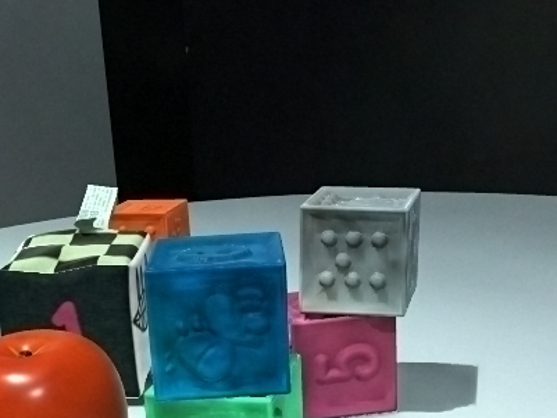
Input: Is the blue block's width bigger than 0.11 m? Reply YES or NO.
Output: NO.
Input: Looking at this photo, what's the depth of the grey cube at pixel [343, 239]?
Output: 0.456 m.
Input: How far is the blue block from me, looking through this camera?
Output: 0.367 m.
